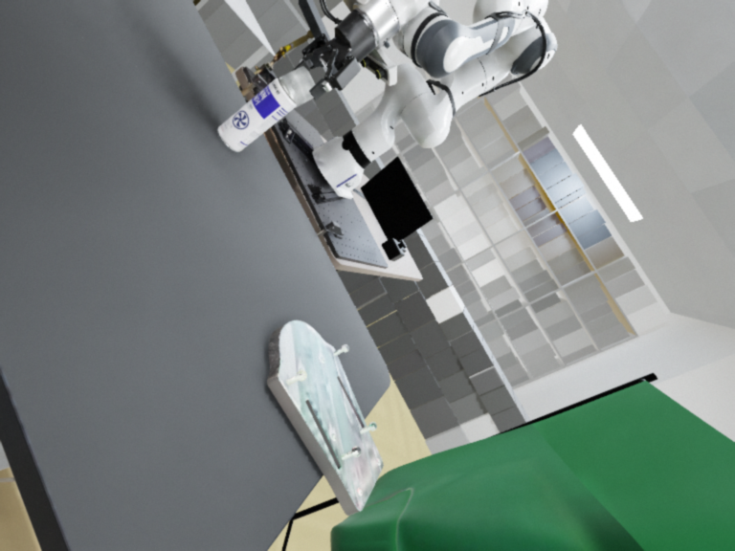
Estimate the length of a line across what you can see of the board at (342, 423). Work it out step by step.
Real span ≈ 27.5 cm
Edges: (283, 325), (376, 480)
Span in pixels = √((376 − 283)² + (480 − 325)²) = 181 px
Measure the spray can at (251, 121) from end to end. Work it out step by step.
Real span ≈ 17.3 cm
Edges: (224, 144), (289, 89)
Span in pixels = √((289 − 224)² + (144 − 89)²) = 85 px
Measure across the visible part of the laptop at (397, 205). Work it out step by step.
Real span ≈ 33.7 cm
Edges: (378, 172), (412, 232)
Span in pixels = √((412 − 378)² + (232 − 172)²) = 69 px
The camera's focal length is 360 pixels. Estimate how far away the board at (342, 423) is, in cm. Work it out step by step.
Distance from the camera = focal length × real span / span in pixels = 360 × 27.5 / 181 = 54.7 cm
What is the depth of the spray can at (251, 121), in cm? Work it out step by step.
Distance from the camera = focal length × real span / span in pixels = 360 × 17.3 / 85 = 73.3 cm
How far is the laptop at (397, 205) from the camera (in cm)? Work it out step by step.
Distance from the camera = focal length × real span / span in pixels = 360 × 33.7 / 69 = 175.8 cm
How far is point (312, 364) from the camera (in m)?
0.552
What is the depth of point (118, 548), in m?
0.254
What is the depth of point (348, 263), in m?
1.010
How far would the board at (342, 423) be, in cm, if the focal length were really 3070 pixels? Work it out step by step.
Distance from the camera = focal length × real span / span in pixels = 3070 × 27.5 / 181 = 466.4 cm
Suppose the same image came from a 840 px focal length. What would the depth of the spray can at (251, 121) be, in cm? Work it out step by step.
Distance from the camera = focal length × real span / span in pixels = 840 × 17.3 / 85 = 171.0 cm
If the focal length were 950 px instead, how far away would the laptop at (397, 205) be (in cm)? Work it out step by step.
Distance from the camera = focal length × real span / span in pixels = 950 × 33.7 / 69 = 464.0 cm
